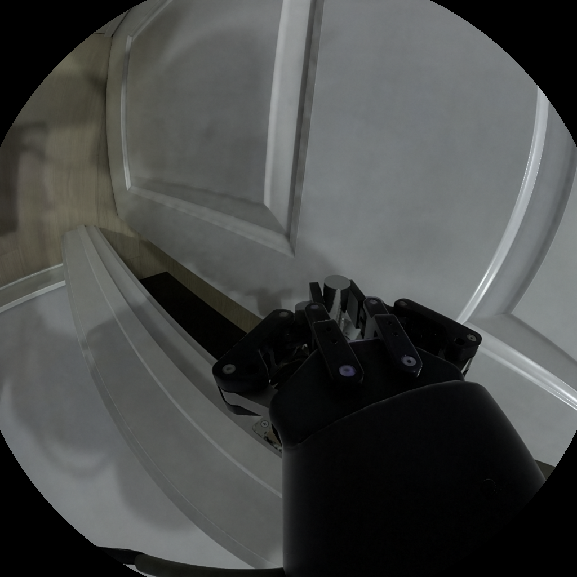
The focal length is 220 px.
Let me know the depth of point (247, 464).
5.9 inches
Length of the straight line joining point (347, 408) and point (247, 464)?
6.0 inches
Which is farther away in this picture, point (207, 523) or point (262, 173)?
point (262, 173)
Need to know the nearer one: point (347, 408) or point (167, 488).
point (347, 408)
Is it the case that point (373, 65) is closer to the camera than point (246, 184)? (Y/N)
Y
